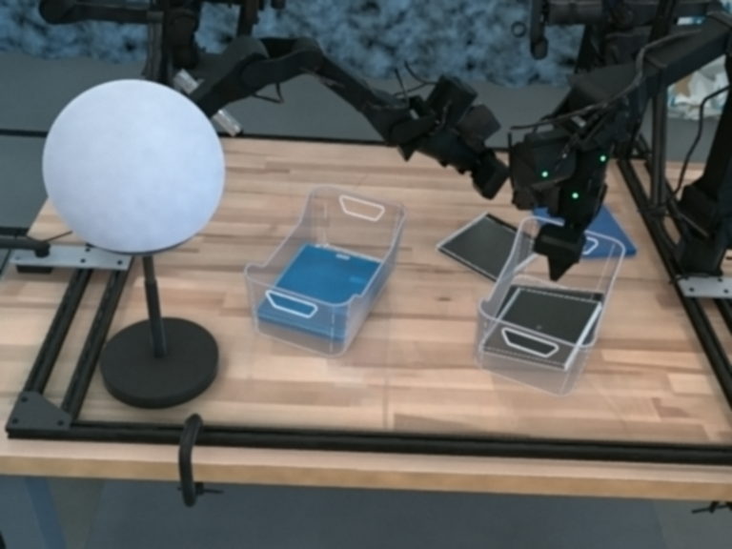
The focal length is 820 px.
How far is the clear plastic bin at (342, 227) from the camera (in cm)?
122.3
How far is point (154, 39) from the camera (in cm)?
137.9
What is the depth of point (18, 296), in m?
1.19
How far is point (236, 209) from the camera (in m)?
1.40
